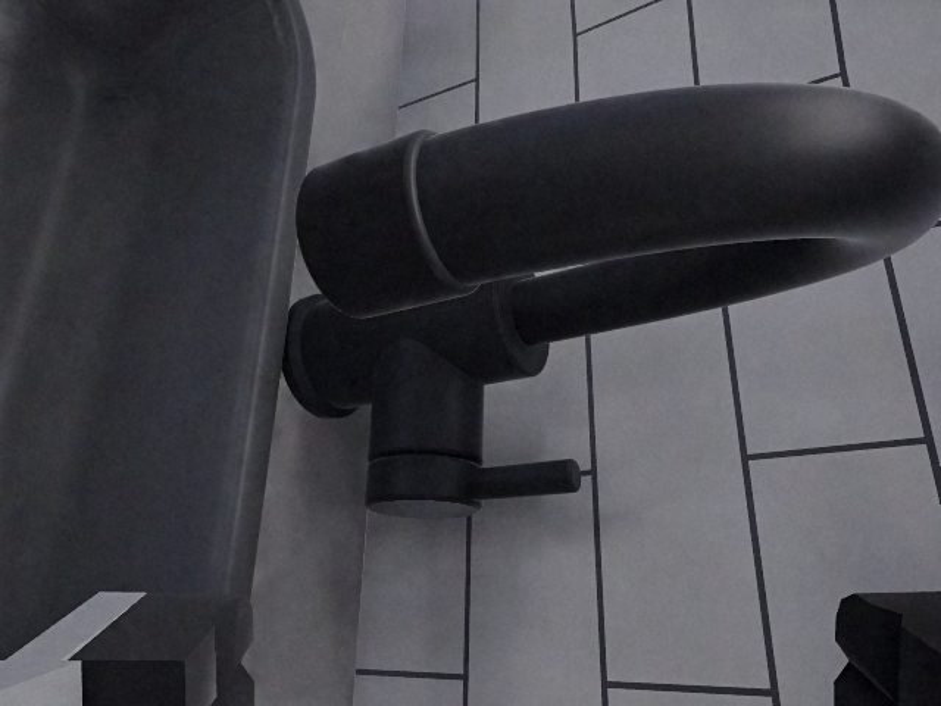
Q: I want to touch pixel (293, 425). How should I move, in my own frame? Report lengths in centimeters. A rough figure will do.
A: Left by 6 cm, then up by 1 cm, then forward by 12 cm
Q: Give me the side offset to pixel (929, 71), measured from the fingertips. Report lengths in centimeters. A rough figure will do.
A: Right by 11 cm
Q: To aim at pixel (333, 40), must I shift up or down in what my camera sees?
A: Up
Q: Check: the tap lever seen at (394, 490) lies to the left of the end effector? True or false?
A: True
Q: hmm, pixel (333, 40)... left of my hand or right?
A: Left
